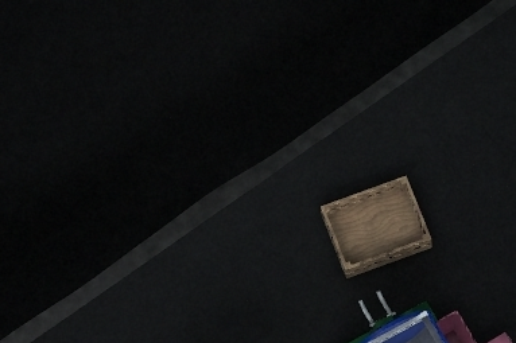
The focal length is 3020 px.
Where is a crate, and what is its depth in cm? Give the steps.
Pixel: (387, 205)
Endpoints: (363, 191), (389, 262)
Apparent size = sqrt((389 - 363)^2 + (262 - 191)^2) = 76 px
True size ≈ 9.3 cm
Depth = focal length * true size / apparent size = 3020 * 9.3 / 76 = 369.6 cm
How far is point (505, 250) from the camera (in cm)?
371.0
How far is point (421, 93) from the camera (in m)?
3.774
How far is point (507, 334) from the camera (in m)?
3.616
